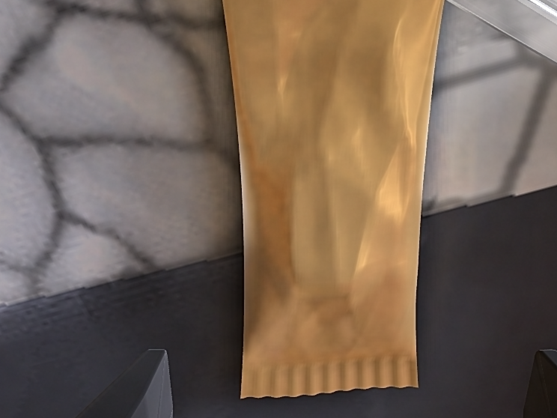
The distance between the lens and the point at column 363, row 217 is 12.1 cm.
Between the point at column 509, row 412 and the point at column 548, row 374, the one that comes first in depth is the point at column 548, row 374.
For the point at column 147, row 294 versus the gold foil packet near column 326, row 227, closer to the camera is the gold foil packet near column 326, row 227.
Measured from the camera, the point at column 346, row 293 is 12.4 cm away.
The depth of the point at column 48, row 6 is 11.9 cm.
